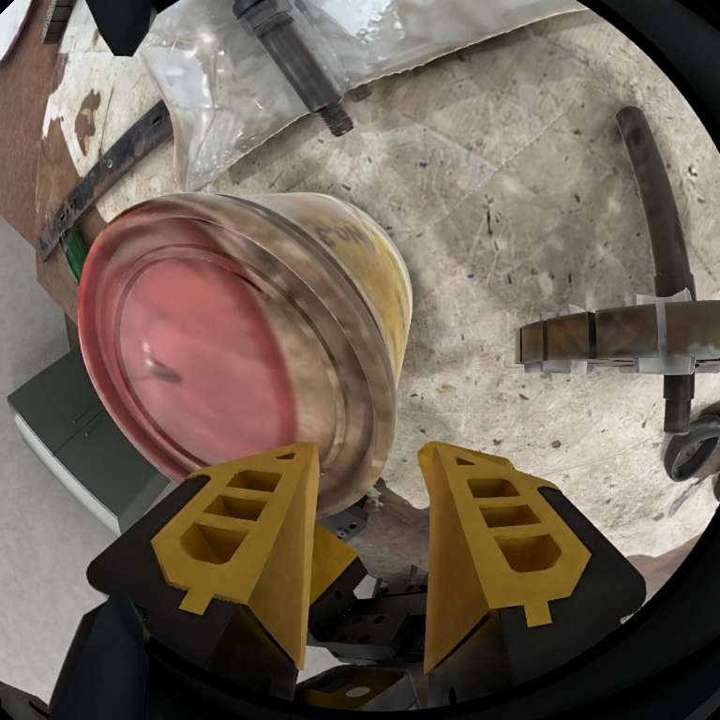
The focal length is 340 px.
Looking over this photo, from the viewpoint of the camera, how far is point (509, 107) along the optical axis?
132 millimetres

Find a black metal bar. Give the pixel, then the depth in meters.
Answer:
(145, 131), 0.175 meters

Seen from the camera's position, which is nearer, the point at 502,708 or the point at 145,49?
the point at 502,708

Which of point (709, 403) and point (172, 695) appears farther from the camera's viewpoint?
point (709, 403)

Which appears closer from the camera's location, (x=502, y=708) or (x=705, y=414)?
(x=502, y=708)

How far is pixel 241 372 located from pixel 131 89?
0.26 metres

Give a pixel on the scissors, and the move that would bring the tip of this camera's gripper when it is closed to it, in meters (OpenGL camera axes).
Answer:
[682,472], offset (0.266, -0.067, -0.090)

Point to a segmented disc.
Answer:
(682, 347)

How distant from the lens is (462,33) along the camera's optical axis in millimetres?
93

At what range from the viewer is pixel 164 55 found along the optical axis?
0.327ft

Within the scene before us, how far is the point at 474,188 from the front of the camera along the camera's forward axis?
0.527 ft

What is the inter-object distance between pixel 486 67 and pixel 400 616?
283mm

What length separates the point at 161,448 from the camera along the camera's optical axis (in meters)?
0.16

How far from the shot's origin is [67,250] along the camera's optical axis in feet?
0.76

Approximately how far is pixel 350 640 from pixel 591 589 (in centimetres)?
15.3

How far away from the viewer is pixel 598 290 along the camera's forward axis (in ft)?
0.54

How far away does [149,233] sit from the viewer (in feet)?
0.33

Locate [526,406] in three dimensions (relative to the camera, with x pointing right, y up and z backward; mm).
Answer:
(114, -32, -215)

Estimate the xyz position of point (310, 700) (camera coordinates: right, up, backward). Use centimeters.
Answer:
(-1.7, -11.9, -7.7)

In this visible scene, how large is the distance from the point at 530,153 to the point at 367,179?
3.56 inches
